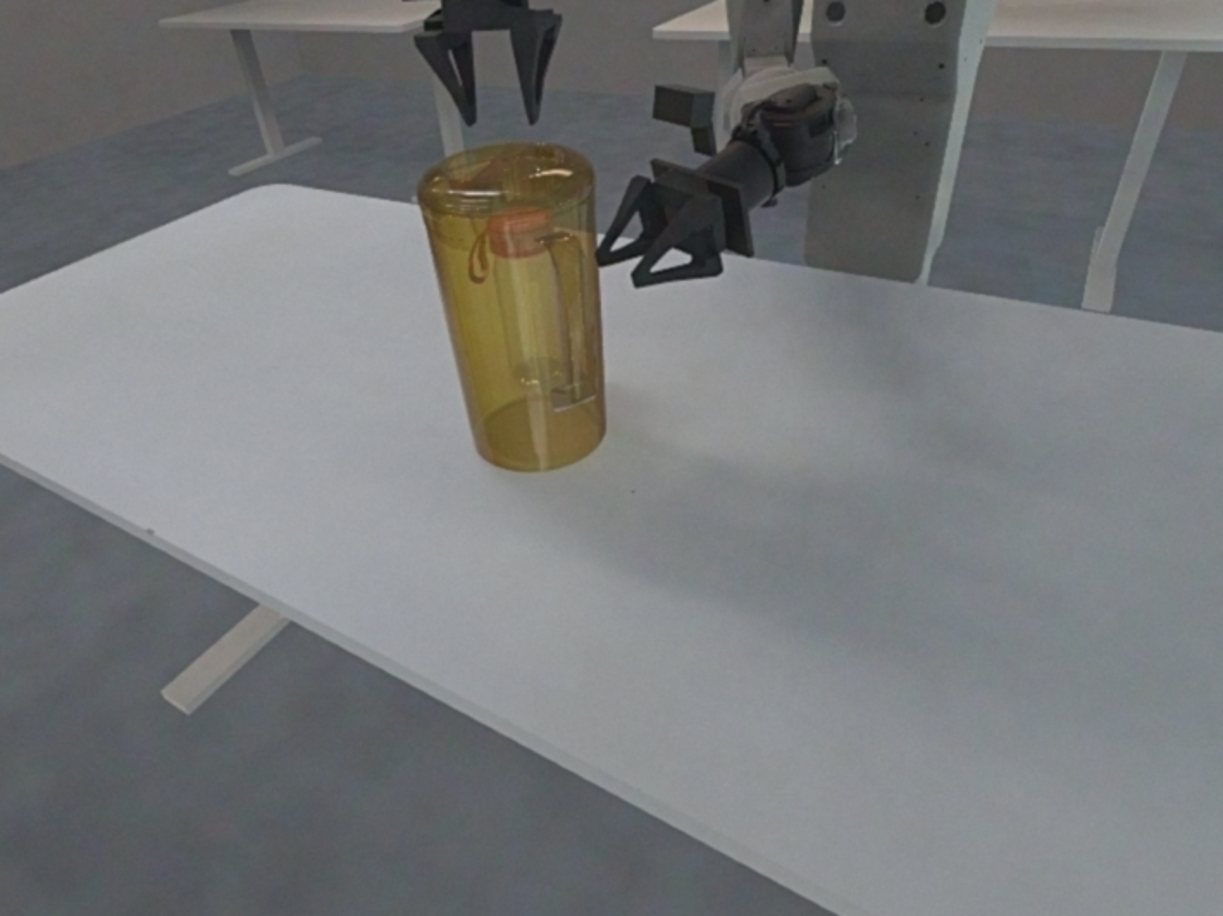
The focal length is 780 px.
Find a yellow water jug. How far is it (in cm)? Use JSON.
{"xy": [522, 422], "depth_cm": 71.0}
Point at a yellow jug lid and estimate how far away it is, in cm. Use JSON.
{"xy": [503, 186], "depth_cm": 59.5}
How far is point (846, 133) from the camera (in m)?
0.666
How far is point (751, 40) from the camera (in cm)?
107.1
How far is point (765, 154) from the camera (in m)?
0.638
